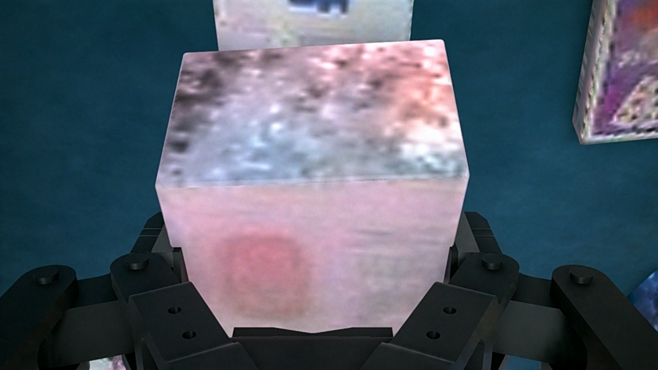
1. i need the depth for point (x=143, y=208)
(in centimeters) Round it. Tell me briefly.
The estimated depth of point (x=143, y=208) from the camera is 42 centimeters.
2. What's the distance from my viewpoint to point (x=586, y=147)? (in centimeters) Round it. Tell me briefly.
Point (x=586, y=147) sits 38 centimeters from the camera.
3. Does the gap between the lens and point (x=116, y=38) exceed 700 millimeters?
No
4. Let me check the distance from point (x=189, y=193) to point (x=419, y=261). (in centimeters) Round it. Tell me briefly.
The distance separating point (x=189, y=193) and point (x=419, y=261) is roughly 6 centimeters.
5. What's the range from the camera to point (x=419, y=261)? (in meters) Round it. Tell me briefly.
The camera is separated from point (x=419, y=261) by 0.18 meters.
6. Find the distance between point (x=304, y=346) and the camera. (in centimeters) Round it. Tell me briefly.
From the viewpoint of this photo, point (x=304, y=346) is 14 centimeters away.
